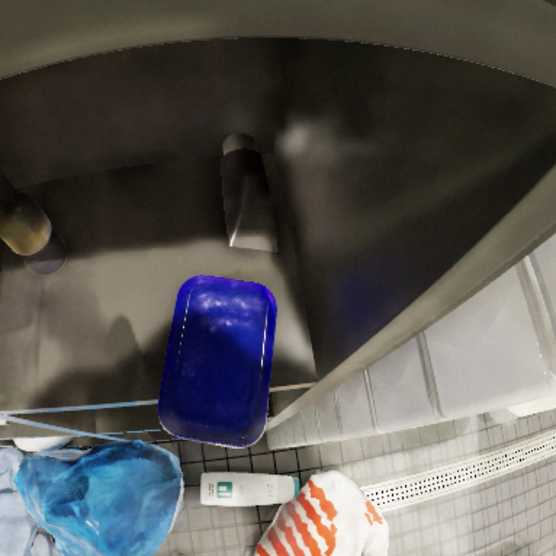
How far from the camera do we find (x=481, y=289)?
4.90 inches

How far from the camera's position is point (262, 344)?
0.231 meters

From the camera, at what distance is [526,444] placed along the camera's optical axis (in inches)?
34.28

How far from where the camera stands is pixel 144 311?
264 millimetres

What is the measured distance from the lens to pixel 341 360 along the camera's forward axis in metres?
0.205

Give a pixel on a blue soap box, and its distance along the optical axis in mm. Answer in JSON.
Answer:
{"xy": [206, 334], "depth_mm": 230}

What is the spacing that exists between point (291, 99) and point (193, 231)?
12.1 centimetres

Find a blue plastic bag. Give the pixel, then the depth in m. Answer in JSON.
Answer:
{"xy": [122, 492], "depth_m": 0.550}

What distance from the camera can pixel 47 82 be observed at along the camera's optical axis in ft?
0.713

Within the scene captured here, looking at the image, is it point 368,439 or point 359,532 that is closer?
point 359,532

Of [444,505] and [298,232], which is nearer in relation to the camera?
[298,232]

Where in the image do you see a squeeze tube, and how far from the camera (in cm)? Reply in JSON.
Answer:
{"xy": [243, 164], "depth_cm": 29.4}

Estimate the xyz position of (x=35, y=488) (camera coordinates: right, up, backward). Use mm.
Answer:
(-397, -335, -497)

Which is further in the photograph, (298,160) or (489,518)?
(489,518)

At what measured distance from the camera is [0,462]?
0.640m

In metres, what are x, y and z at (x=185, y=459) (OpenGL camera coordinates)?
(-0.197, -0.386, -0.769)

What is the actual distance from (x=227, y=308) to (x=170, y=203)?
11.5 centimetres

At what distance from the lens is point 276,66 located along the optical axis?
9.97 inches

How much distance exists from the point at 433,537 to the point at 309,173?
912mm

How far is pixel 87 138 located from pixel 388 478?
87.1 cm
